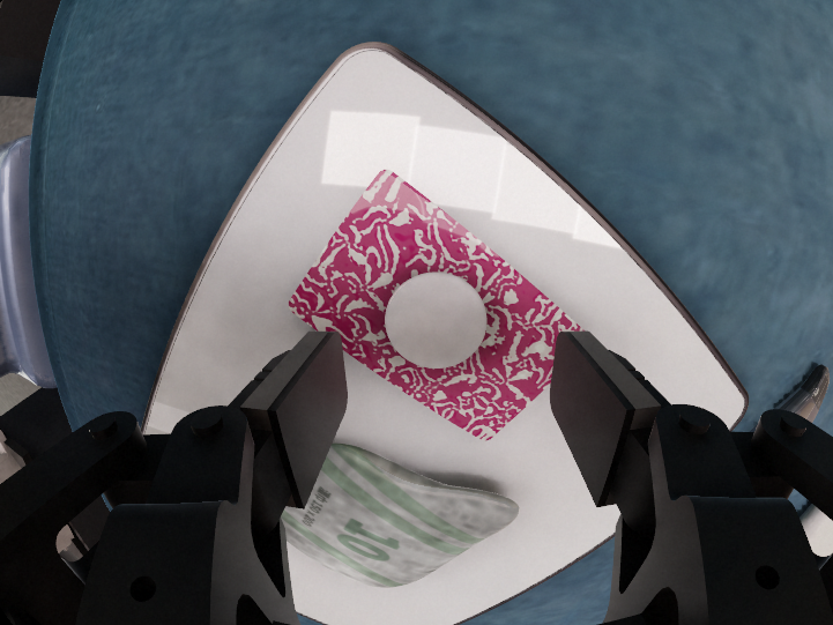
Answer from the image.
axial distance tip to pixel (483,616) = 39 millimetres
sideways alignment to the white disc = 4 millimetres to the left
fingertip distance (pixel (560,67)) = 100 millimetres
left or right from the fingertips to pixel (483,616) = right
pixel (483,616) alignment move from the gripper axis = 26 millimetres to the right; 214 millimetres down
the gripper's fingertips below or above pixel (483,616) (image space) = above
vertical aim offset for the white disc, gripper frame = 6 millimetres up
